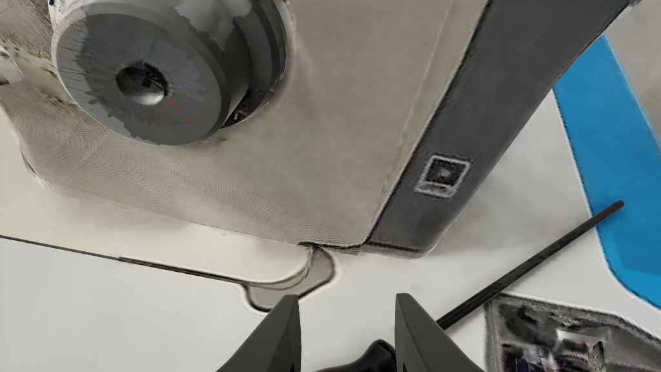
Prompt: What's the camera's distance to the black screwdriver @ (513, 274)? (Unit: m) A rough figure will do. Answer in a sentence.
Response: Along the camera's viewing axis, the black screwdriver @ (513, 274) is 0.23 metres out.

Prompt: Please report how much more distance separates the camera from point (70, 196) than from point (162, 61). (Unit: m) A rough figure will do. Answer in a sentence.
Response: Behind point (162, 61), at a greater camera distance, sits point (70, 196), by 0.10 metres.

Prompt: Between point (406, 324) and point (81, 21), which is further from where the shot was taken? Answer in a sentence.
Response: Looking at point (81, 21) and point (406, 324), the one further back is point (81, 21).

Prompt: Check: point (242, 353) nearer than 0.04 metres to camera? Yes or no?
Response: no

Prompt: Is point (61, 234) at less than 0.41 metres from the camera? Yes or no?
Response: yes

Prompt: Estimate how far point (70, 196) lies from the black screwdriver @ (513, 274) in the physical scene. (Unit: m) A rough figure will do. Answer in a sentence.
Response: The distance from the black screwdriver @ (513, 274) to point (70, 196) is 0.20 metres.

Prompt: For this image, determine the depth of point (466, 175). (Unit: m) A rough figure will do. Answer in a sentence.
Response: Relative to the camera, point (466, 175) sits at a depth of 0.19 metres.

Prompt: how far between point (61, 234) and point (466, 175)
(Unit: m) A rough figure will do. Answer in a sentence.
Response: The straight-line distance between point (61, 234) and point (466, 175) is 0.17 metres.

